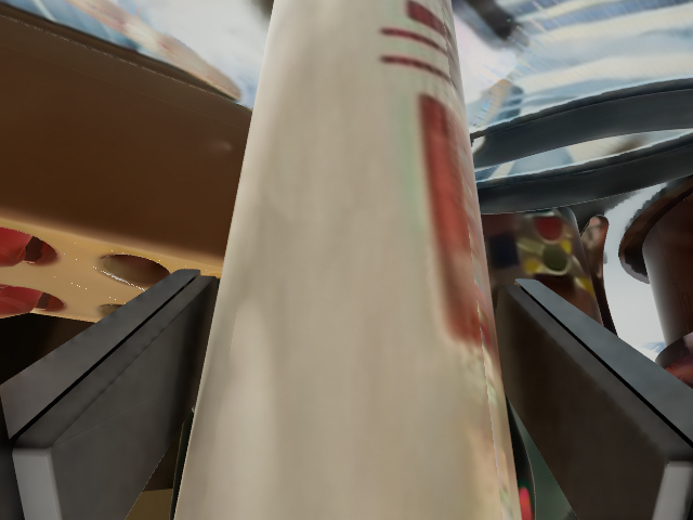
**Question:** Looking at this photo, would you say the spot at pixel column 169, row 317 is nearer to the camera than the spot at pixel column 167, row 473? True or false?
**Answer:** True

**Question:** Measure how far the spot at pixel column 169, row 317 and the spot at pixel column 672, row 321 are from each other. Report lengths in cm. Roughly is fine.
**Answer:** 24 cm

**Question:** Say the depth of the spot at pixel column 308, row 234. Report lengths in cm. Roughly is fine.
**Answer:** 7 cm

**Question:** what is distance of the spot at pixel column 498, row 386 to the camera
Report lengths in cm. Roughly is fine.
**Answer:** 7 cm

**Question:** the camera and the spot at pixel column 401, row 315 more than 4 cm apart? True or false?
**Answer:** True

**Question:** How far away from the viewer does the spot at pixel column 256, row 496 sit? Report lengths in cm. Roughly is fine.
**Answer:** 5 cm

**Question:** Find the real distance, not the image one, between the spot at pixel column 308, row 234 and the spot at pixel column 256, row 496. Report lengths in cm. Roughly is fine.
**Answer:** 4 cm

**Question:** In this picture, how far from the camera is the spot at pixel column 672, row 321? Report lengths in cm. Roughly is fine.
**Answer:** 21 cm

